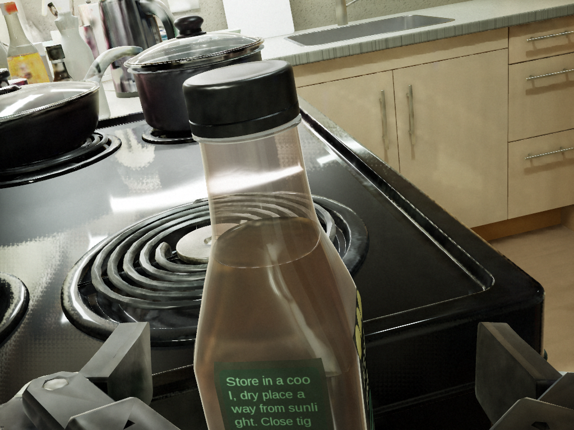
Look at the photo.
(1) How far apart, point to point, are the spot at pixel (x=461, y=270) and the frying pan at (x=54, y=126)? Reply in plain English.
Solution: Measured point to point, the spot at pixel (x=461, y=270) and the frying pan at (x=54, y=126) are 56.4 centimeters apart.
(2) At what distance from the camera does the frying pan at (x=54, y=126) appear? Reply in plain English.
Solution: The frying pan at (x=54, y=126) has a depth from the camera of 73.1 centimeters.
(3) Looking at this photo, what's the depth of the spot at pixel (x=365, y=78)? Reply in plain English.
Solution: Seen from the camera, the spot at pixel (x=365, y=78) lies at a depth of 187.5 centimeters.
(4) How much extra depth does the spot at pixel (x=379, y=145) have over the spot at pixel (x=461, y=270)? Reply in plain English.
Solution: The camera's distance to the spot at pixel (x=379, y=145) is greater than its distance to the spot at pixel (x=461, y=270) by 160.1 centimeters.
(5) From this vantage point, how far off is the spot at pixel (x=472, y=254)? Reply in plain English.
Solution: The depth of the spot at pixel (x=472, y=254) is 36.6 centimeters.
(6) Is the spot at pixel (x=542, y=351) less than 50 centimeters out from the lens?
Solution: yep
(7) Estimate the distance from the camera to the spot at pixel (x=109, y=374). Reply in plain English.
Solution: The spot at pixel (x=109, y=374) has a depth from the camera of 11.7 centimeters.
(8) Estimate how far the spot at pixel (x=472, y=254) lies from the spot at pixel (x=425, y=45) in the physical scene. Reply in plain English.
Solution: The distance separating the spot at pixel (x=425, y=45) and the spot at pixel (x=472, y=254) is roughly 165.0 centimeters.
